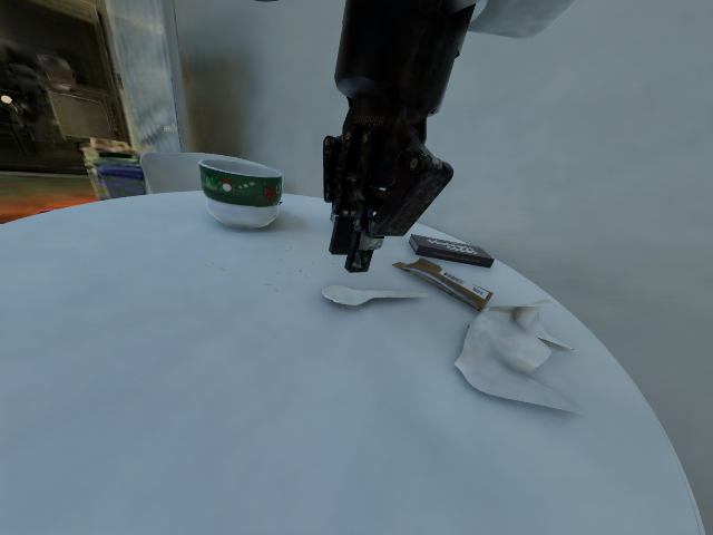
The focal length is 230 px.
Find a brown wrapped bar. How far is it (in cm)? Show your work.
Location: (425, 268)
Edge pixels: (410, 263), (487, 302)
Size in the image = √((487 - 410)² + (302 - 263)²) = 86 px
Physical size ≈ 11.7 cm
Distance = focal length · physical size / size in the image = 230 · 11.7 / 86 = 31.3 cm
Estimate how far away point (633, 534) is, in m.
0.124
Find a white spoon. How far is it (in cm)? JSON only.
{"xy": [350, 295], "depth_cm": 26.4}
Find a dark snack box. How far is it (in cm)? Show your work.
Location: (451, 255)
Edge pixels: (409, 243), (494, 259)
Size in the image = √((494 - 409)² + (259 - 243)²) = 86 px
Physical size ≈ 16.4 cm
Distance = focal length · physical size / size in the image = 230 · 16.4 / 86 = 43.9 cm
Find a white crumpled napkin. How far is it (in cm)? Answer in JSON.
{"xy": [485, 359], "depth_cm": 21.2}
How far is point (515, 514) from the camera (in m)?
0.122
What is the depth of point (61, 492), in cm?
9.8
